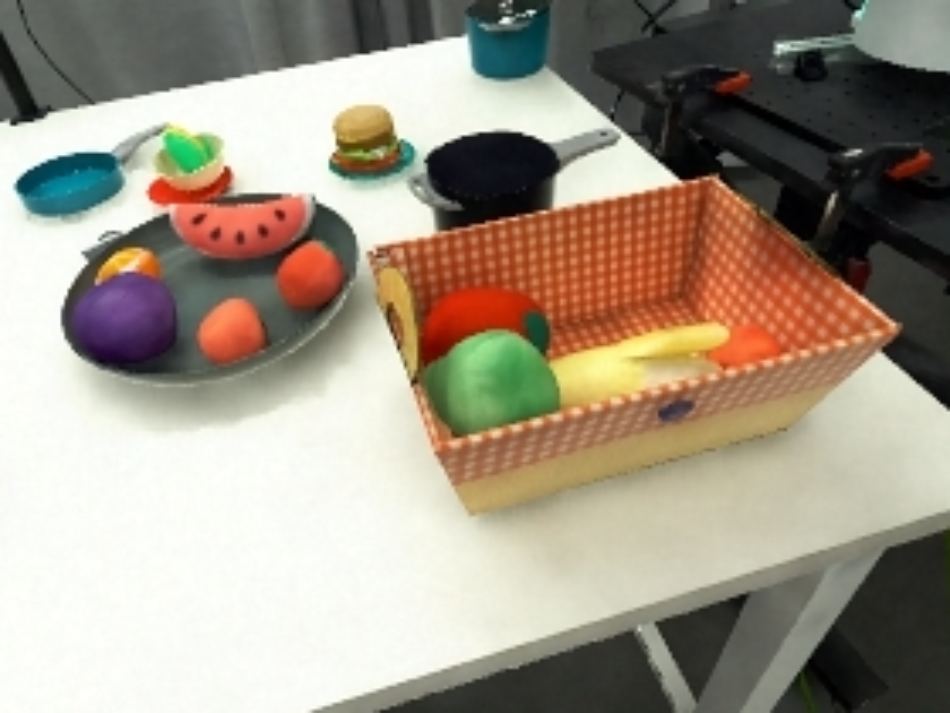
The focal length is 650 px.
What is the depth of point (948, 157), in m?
0.555
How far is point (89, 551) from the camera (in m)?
0.403
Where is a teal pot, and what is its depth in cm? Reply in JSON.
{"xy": [520, 52], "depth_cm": 86.1}
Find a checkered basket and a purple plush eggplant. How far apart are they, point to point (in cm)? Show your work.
Checkered basket: pixel (575, 276), depth ≈ 48.6 cm
Purple plush eggplant: pixel (117, 307), depth ≈ 48.3 cm
Gap across the image ≈ 34.1 cm
Depth gap = 48.6 − 48.3 = 0.3 cm
Distance = √(gap across the image² + depth gap²) = √(34.1² + 0.3²) = 34.1 cm
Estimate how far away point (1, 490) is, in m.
0.446
